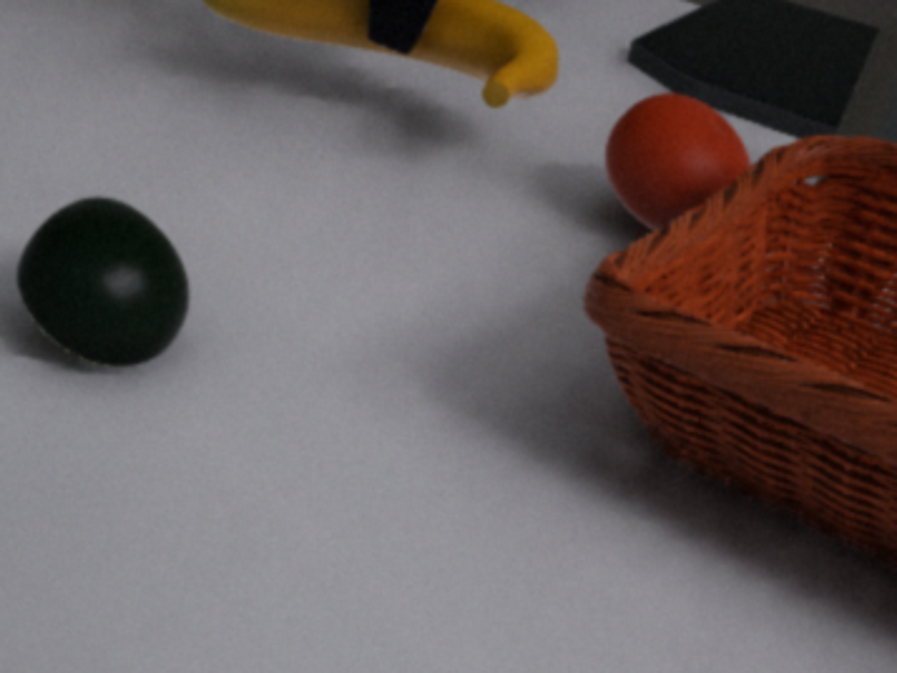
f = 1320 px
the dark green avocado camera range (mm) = 436
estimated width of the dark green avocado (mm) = 59
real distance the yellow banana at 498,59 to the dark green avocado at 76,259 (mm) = 253
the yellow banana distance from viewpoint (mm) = 590
